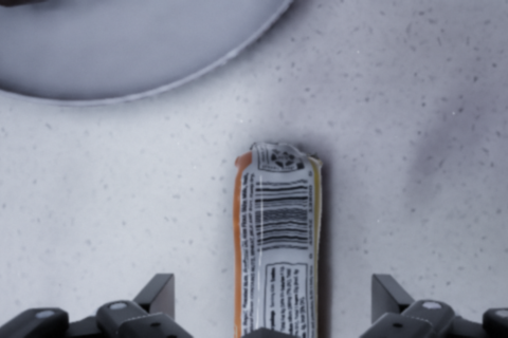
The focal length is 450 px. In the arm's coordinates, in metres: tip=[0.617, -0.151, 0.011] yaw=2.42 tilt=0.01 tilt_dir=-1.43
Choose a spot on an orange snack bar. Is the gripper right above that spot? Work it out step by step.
Orange snack bar: at (265, 217)
Spot straight below the gripper: (272, 273)
Gap right in the image ≈ -0.003 m
Gap up in the image ≈ 0.026 m
Image right, in the arm's axes = (cos(yaw), sin(yaw)) = (cos(2.42), sin(2.42)) = (-0.751, 0.661)
Image up, in the arm's axes = (-sin(yaw), cos(yaw)) = (-0.661, -0.751)
Move = gap right × image right + gap up × image up = -0.003 × (-0.751, 0.661) + 0.026 × (-0.661, -0.751) = (-0.015, -0.022) m
Goal = tip + move = (0.617, -0.151) + (-0.015, -0.022) = (0.602, -0.173) m
Distance to move = √((-0.015)² + (-0.022)²) = 0.027 m
Lined up (within 0.02 m)? 0.027 ≥ 0.02, so no
